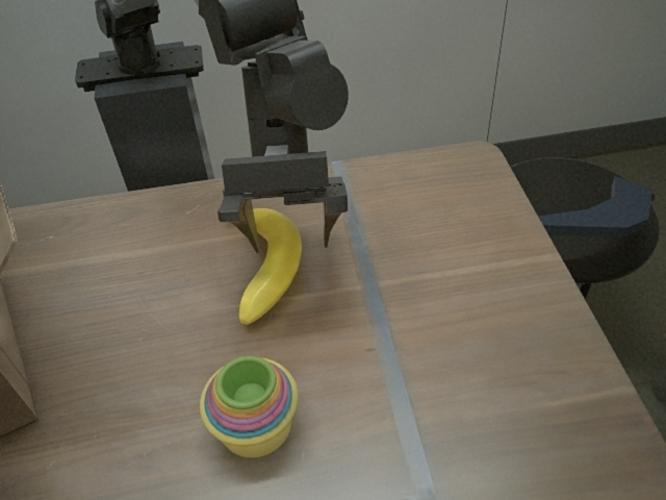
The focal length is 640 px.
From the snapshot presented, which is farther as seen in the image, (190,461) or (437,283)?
(437,283)

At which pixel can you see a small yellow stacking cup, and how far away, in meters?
(246,410), 0.521 meters

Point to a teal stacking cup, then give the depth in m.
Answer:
[214,422], 0.537 m

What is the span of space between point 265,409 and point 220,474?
3.34 inches

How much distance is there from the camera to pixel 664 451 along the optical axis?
558 millimetres

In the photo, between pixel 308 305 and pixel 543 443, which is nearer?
pixel 543 443

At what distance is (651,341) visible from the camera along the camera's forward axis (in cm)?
169.1

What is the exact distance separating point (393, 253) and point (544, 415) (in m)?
0.24

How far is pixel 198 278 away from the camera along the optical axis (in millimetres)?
716

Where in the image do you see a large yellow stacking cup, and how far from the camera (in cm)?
(266, 447), 55.2 cm

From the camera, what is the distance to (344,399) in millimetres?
605

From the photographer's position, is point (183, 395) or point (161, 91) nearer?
point (183, 395)

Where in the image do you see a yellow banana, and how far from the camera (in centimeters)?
(262, 291), 66.0 centimeters

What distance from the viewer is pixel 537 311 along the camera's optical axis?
0.67m

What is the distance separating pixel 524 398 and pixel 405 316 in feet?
0.47

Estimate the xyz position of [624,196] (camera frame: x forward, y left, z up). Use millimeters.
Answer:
(1214, -554, 102)

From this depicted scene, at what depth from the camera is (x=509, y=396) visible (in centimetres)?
60.0

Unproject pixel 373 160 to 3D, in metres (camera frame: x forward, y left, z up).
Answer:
(0.845, -0.053, 0.118)

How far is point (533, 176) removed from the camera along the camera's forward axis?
1.49 metres

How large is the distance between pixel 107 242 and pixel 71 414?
227 millimetres

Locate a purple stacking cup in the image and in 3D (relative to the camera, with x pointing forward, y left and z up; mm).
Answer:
(275, 407), at (532, 48, -131)

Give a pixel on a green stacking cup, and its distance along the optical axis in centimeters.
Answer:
(232,386), 55.4 centimeters

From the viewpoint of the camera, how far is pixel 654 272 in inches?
72.86
